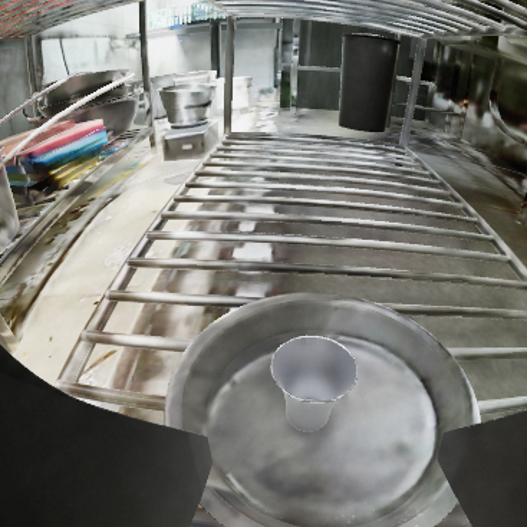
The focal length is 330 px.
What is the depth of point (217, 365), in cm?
30.4
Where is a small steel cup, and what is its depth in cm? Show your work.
Position in the image: (328, 362)
Endpoints: (285, 406), (336, 342)
Size in pixels = sqrt((336 - 285)^2 + (406 - 342)^2) = 82 px
Actual size: about 6.4 cm
Depth = focal length * actual size / size in pixels = 330 * 6.4 / 82 = 25.8 cm
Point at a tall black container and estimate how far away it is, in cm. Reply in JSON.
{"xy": [371, 104], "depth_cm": 165.7}
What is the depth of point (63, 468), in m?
0.032
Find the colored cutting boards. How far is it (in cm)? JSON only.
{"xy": [71, 175], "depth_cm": 69.9}
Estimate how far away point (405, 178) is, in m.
0.844
